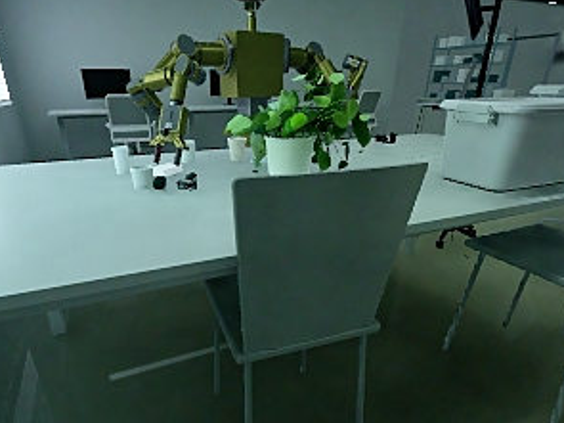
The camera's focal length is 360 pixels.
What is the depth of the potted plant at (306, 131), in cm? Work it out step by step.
Actual span ≈ 38.6 cm
Edge pixels: (254, 165), (356, 99)
Apparent span = sqrt((356 - 254)^2 + (165 - 99)^2) = 121 px
Distance = focal length * actual span / apparent span = 360 * 38.6 / 121 = 114.8 cm
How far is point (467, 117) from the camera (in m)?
1.019
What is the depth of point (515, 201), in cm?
95.6
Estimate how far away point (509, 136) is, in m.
0.954
